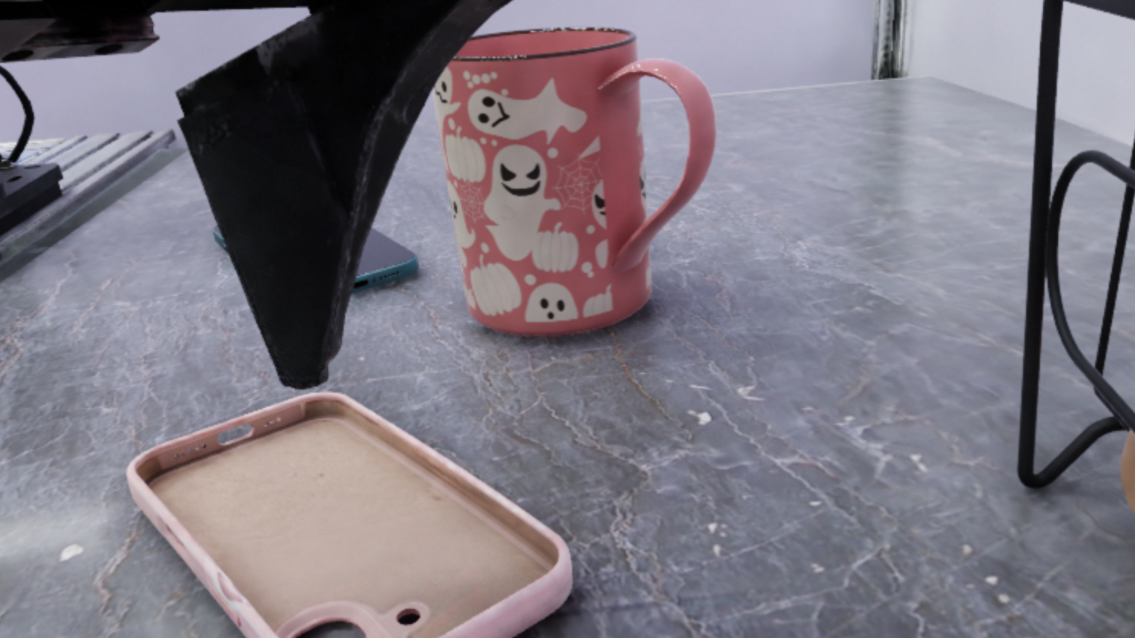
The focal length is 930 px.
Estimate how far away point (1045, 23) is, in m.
0.227
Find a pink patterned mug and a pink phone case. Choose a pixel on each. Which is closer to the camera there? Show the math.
Pink patterned mug: at (568, 131), depth ~ 36.5 cm
Pink phone case: at (356, 497), depth ~ 29.3 cm
Comparison: 29.3 < 36.5
Answer: pink phone case
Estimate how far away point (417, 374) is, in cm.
37.9
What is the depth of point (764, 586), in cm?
25.0
